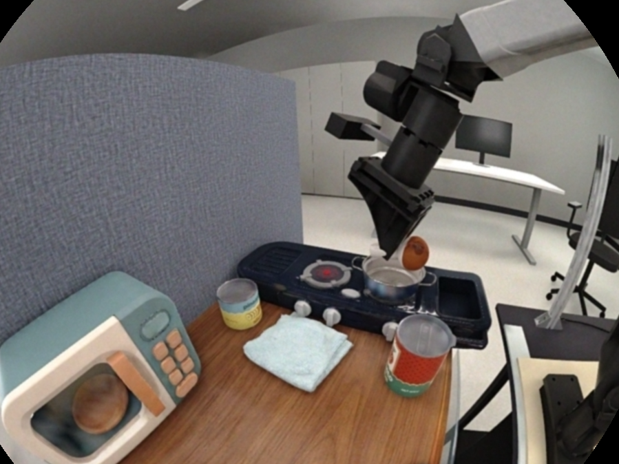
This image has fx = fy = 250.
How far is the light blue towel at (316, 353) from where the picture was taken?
11.5 in
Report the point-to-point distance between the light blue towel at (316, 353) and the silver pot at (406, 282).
7.3 in
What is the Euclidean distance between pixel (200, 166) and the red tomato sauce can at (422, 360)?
15.7 in
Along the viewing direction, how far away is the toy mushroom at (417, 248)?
10.9 in
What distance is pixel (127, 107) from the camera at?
8.8 in
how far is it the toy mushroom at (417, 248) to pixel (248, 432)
11.3 in
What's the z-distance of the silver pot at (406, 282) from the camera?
14.7 in
